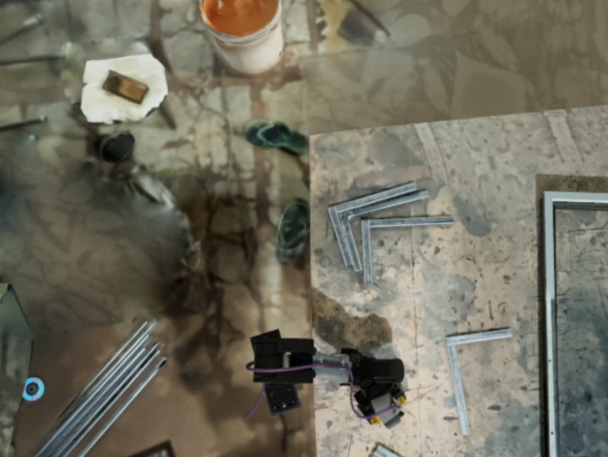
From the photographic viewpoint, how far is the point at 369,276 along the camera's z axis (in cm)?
193.7

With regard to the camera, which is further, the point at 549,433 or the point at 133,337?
the point at 133,337

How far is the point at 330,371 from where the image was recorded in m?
1.572

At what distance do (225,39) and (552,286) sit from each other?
1.465 meters

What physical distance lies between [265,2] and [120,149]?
0.792 meters

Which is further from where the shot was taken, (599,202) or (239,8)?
(239,8)

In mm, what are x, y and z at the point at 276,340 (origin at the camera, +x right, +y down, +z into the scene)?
(-57, 232, 1502)

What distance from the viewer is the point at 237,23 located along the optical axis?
270.8 cm

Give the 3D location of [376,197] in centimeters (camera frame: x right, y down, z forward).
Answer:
(19.8, -8.6, 199.1)

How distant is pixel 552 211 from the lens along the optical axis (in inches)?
73.37

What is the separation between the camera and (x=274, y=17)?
2566 millimetres

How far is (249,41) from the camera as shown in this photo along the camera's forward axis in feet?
8.580

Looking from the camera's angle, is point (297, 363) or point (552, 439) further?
point (552, 439)

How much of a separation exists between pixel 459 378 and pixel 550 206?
501mm

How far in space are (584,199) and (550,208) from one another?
92 millimetres

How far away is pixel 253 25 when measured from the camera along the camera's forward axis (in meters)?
2.702

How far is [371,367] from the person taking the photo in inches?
66.88
